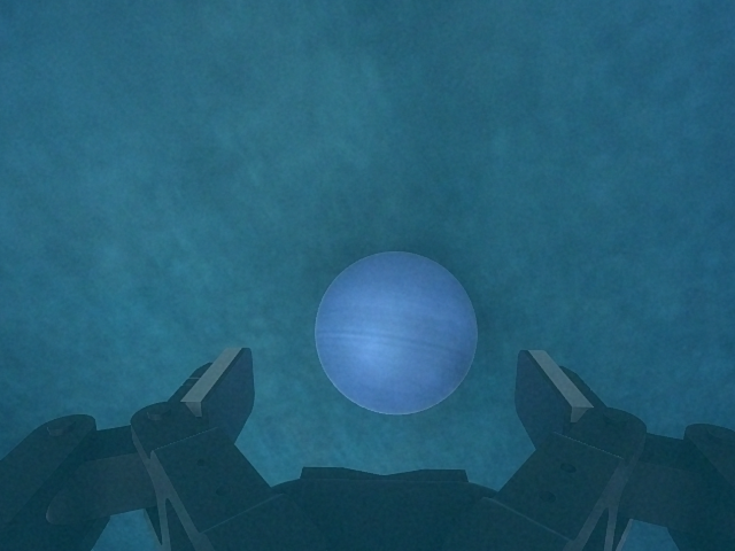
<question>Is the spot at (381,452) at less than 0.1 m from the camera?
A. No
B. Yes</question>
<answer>A</answer>
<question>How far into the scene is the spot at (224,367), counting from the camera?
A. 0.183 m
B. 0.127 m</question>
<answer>B</answer>
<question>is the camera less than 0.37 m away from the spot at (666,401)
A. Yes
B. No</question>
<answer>A</answer>
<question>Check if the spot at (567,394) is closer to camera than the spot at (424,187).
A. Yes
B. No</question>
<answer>A</answer>
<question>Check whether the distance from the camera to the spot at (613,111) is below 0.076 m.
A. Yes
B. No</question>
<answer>B</answer>
